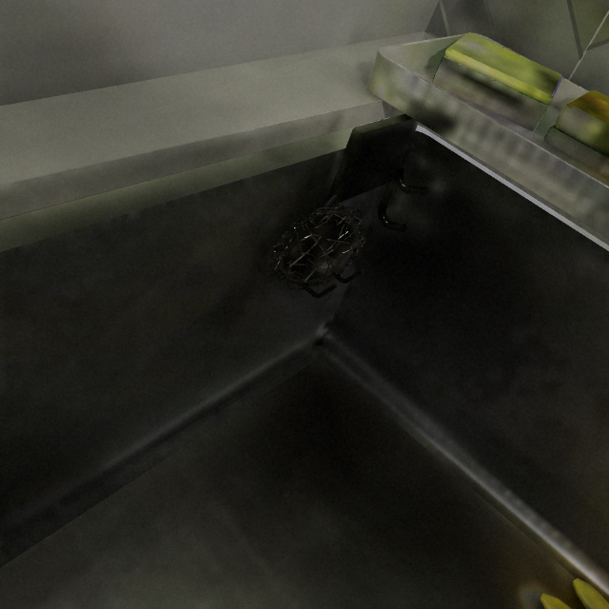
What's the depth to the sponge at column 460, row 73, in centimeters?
45.3 cm.

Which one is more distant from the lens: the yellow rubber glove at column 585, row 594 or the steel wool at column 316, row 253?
The yellow rubber glove.

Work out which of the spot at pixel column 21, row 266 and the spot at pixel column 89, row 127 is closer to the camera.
The spot at pixel column 21, row 266.

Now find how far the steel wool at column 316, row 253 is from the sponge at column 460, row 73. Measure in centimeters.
19.1 cm.

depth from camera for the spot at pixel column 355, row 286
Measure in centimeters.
53.7 cm.

